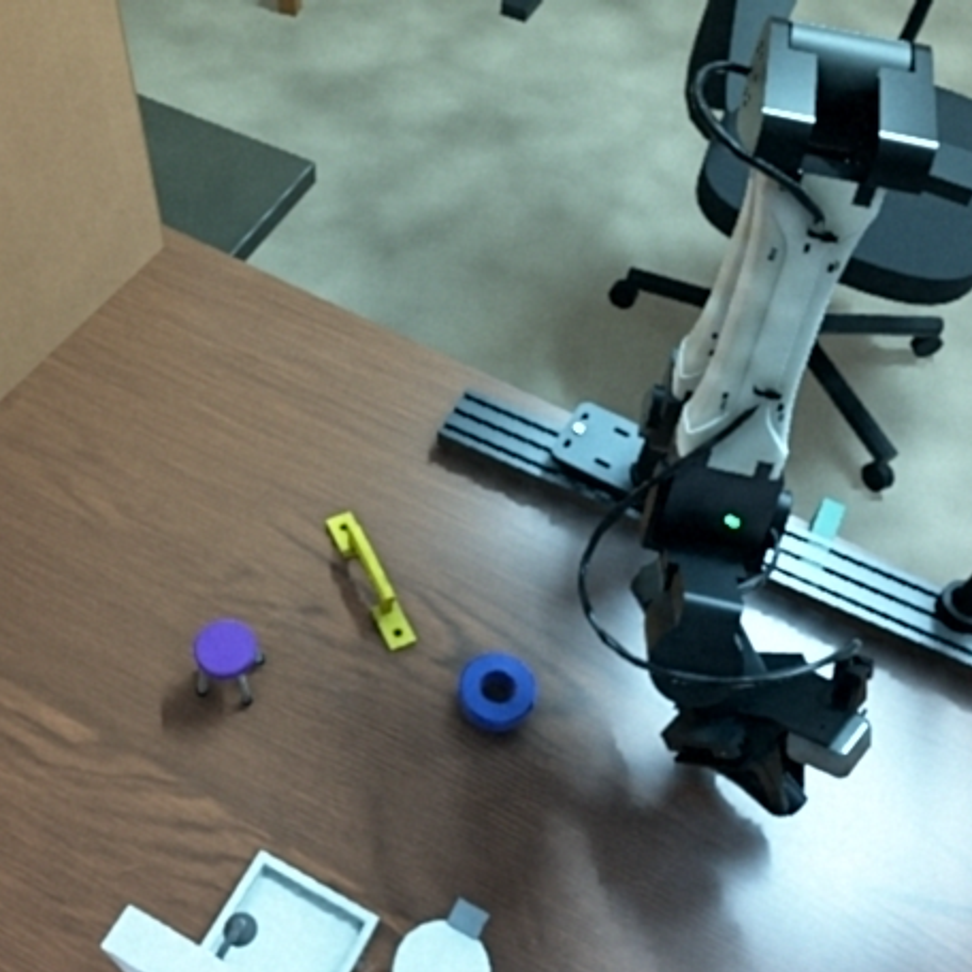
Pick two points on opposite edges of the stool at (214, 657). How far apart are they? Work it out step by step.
Real span: about 4.3 cm
Edge pixels: (194, 653), (251, 666)
Span in the image = sqrt((251 - 194)^2 + (666 - 653)^2) = 58 px
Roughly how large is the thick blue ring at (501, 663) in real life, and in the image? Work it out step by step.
Real span: about 6.3 cm
Edge pixels: (497, 652), (497, 731)
Span in the image = 731 - 652 = 79 px
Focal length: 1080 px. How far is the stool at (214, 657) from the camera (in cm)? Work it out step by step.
Distance from the camera = focal length * real span / span in the image = 1080 * 4.3 / 58 = 80.1 cm
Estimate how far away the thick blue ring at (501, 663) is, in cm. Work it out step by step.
Distance from the camera = focal length * real span / span in the image = 1080 * 6.3 / 79 = 86.1 cm
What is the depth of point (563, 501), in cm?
96.6
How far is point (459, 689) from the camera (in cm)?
83.5
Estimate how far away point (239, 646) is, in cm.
81.2
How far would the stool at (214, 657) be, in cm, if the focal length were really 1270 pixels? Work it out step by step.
Distance from the camera = focal length * real span / span in the image = 1270 * 4.3 / 58 = 94.2 cm
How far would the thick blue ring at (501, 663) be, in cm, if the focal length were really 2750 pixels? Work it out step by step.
Distance from the camera = focal length * real span / span in the image = 2750 * 6.3 / 79 = 219.3 cm
